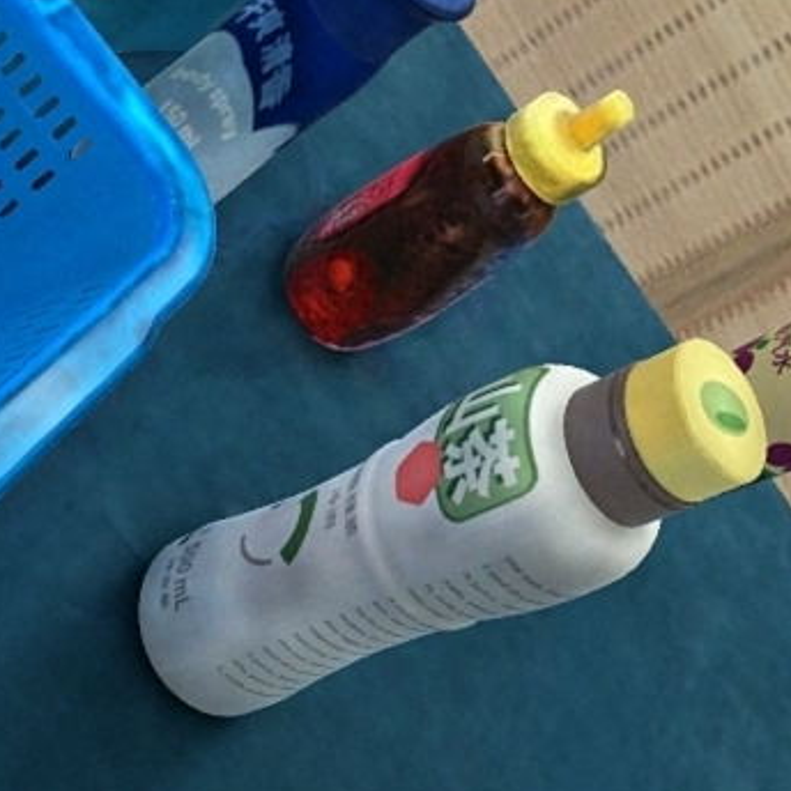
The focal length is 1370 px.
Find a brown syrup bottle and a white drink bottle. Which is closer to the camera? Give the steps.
Brown syrup bottle: at (405, 279), depth: about 54.6 cm
White drink bottle: at (527, 530), depth: about 36.3 cm
Compare the depths: 36.3 < 54.6
Closer: white drink bottle
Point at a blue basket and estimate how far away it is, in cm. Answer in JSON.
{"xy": [65, 270], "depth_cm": 42.2}
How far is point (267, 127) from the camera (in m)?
0.471
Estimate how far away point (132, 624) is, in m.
0.470
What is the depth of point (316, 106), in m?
0.464
